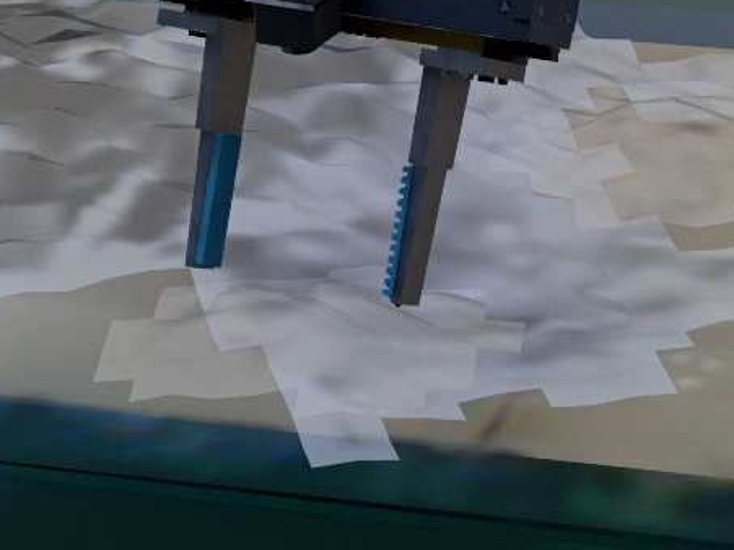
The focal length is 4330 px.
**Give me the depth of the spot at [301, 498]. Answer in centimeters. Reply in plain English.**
About 148 centimetres.

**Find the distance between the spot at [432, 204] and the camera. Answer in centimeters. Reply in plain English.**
Estimated at 153 centimetres.

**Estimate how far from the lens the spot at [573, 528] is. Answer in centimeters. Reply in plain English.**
The spot at [573, 528] sits about 145 centimetres away.

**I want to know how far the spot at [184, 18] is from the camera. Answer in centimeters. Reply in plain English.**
It's roughly 155 centimetres from the lens.

